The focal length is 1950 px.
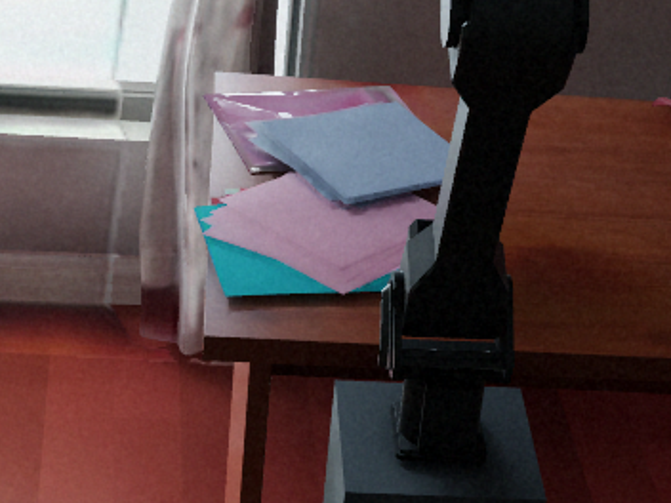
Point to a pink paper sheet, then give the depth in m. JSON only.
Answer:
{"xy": [372, 225], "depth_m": 1.648}

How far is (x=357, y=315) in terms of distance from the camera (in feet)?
5.03

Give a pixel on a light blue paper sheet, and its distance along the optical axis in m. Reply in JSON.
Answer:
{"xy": [384, 162], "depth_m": 1.736}

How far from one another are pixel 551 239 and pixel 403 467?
1.230 feet

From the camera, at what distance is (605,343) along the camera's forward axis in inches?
60.13

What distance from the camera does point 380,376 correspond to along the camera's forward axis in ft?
6.58

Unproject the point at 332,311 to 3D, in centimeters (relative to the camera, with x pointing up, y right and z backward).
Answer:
(-4.7, -0.2, -153.6)

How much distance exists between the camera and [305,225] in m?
1.64

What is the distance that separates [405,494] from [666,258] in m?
0.43

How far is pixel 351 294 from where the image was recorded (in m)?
1.56

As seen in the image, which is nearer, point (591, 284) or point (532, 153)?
point (591, 284)

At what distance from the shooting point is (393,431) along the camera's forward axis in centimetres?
138.9

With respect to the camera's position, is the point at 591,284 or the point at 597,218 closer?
the point at 591,284

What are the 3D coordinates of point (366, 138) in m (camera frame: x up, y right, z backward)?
(0.103, 0.029, -1.776)

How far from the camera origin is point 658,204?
1.74 metres

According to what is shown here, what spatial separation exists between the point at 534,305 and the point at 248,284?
0.23 meters

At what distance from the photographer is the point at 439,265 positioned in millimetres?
1306

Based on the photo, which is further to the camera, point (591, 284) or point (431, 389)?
point (591, 284)

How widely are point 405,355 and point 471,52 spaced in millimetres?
270
